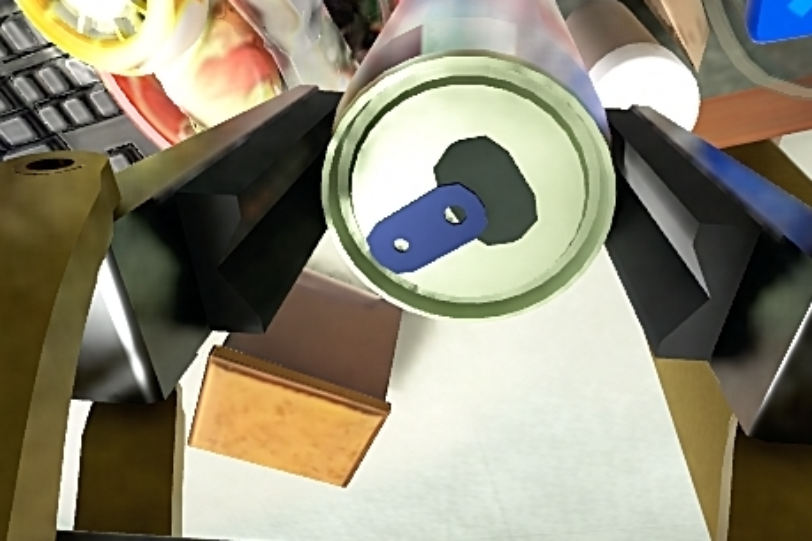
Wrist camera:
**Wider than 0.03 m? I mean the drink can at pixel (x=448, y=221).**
yes

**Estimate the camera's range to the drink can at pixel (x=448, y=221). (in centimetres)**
10.1

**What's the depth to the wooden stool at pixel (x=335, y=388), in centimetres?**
91.0

